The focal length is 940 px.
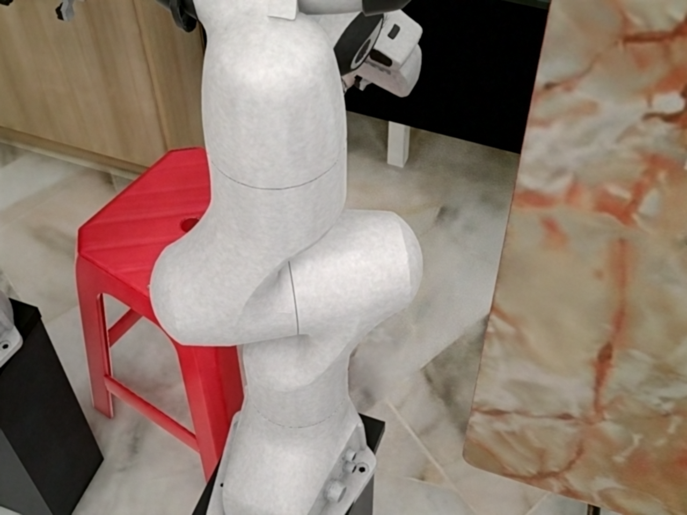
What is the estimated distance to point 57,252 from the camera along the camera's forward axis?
195.4 centimetres

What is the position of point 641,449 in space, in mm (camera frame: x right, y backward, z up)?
(384, -1207, -247)

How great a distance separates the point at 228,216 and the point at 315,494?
16.24 inches

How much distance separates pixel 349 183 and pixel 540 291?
104.6 cm

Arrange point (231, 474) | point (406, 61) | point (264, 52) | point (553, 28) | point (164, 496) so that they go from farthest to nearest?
point (164, 496) > point (406, 61) > point (231, 474) > point (553, 28) > point (264, 52)

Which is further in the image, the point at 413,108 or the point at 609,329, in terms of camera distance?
the point at 413,108

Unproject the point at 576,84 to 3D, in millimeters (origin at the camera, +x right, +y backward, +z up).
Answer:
(214, -860, 159)

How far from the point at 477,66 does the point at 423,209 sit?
42.0cm

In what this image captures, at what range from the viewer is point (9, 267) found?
1930 mm

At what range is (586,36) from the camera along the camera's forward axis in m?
0.822

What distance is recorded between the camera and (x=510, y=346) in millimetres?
1154

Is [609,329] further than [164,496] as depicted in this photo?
No

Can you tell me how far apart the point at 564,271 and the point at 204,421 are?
672 millimetres

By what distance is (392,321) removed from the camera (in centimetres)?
183.7

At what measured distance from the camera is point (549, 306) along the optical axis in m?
1.079

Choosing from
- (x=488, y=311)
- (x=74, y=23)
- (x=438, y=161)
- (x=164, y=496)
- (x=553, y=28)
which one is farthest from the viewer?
(x=438, y=161)

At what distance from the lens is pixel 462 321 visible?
1.836 m

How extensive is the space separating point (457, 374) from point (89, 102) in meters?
0.907

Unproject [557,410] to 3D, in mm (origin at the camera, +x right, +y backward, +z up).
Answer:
(277, -1210, -197)

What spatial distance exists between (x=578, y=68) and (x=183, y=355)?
2.476 ft

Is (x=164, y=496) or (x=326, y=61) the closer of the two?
(x=326, y=61)

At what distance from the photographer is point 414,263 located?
862 mm

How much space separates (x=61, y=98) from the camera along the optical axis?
75.20 inches
